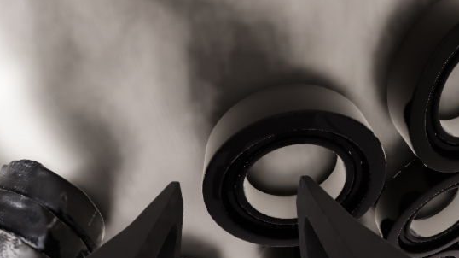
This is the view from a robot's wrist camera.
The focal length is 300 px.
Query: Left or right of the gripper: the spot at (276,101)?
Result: Right.
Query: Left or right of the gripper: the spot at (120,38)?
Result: Left.
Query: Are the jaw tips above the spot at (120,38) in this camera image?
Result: No.
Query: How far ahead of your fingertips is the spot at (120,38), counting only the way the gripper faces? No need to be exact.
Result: Approximately 2cm.
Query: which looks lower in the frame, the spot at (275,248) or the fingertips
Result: The spot at (275,248).
